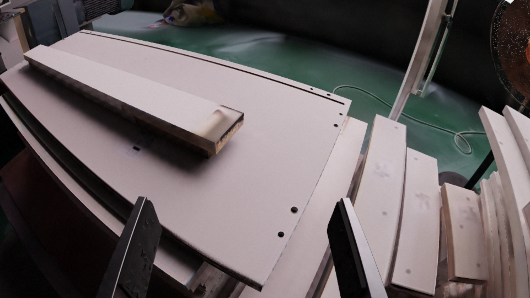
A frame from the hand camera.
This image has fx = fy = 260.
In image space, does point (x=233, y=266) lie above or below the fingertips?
Below
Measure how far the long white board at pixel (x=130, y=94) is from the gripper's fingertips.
29.2 cm
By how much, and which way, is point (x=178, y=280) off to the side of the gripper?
Left 6.3 cm
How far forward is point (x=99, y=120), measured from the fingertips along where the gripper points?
22.5 cm
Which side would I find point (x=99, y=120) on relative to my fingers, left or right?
Left
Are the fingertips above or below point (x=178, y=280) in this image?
Above
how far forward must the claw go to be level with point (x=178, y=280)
2.2 cm
